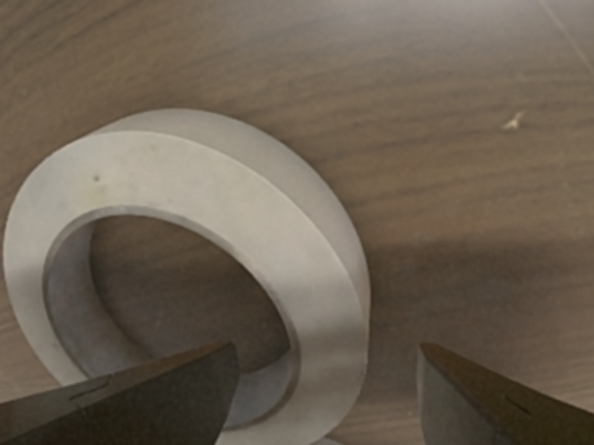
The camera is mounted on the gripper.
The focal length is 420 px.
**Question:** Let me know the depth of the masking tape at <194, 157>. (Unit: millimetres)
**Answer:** 84

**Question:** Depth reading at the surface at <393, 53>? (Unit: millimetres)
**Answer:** 91

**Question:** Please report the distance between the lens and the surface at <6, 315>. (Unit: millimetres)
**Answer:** 157

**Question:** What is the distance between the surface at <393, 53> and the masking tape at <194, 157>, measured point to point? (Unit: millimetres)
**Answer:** 50

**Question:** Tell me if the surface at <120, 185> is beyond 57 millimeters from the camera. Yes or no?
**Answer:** Yes

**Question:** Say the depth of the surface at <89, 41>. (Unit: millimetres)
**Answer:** 101

